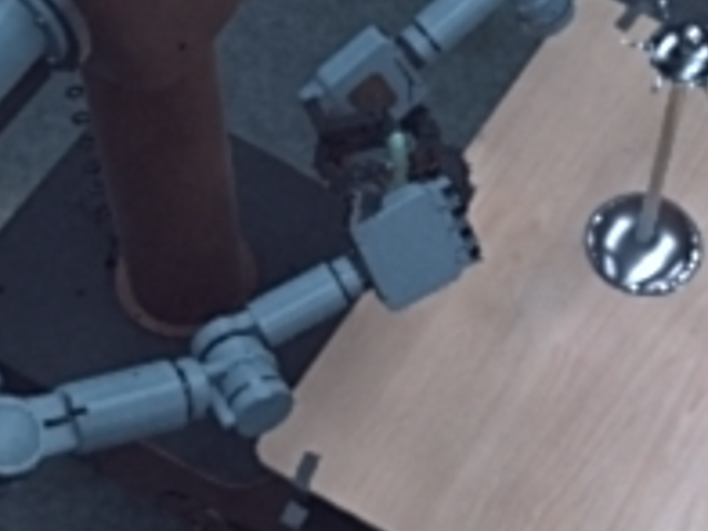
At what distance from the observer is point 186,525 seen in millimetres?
2715

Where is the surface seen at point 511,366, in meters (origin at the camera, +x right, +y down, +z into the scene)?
(0.185, 0.119, 2.205)

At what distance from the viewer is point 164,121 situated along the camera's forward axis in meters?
2.175

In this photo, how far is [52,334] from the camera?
260.6 cm

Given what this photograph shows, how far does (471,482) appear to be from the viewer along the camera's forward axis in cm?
213.2

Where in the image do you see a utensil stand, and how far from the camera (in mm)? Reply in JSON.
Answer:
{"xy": [652, 232], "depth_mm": 2255}

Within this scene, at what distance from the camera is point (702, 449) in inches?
84.59

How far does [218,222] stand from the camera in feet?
7.924

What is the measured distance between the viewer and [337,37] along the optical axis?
320.1 cm

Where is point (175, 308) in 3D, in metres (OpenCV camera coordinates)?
(-0.235, 0.059, 2.555)

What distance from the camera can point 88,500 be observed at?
2.787 meters
